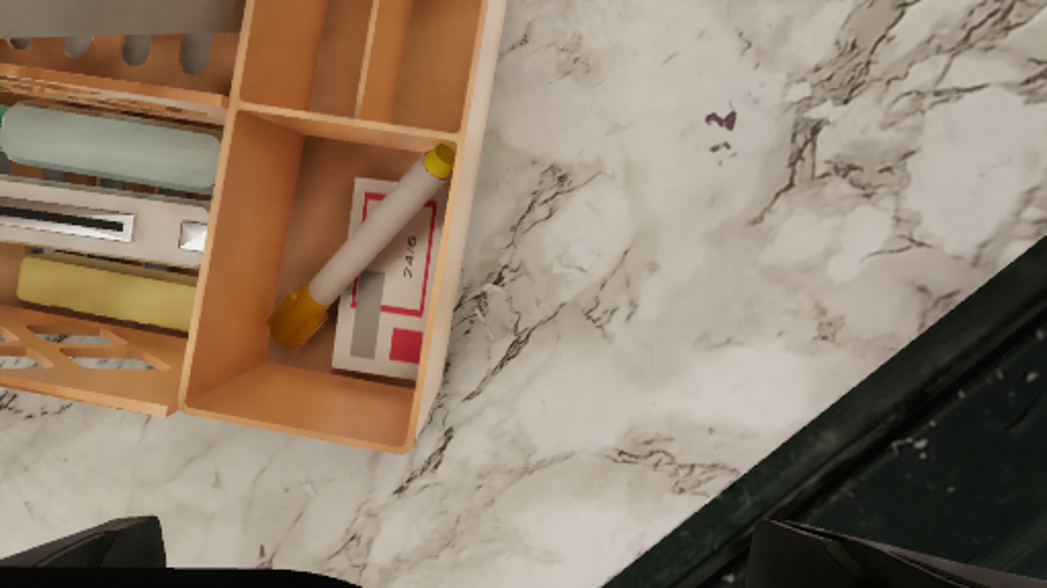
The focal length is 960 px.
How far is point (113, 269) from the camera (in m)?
0.320
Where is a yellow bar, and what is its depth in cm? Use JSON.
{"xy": [97, 296], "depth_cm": 31.8}
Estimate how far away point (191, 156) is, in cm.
31.2
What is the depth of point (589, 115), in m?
0.324
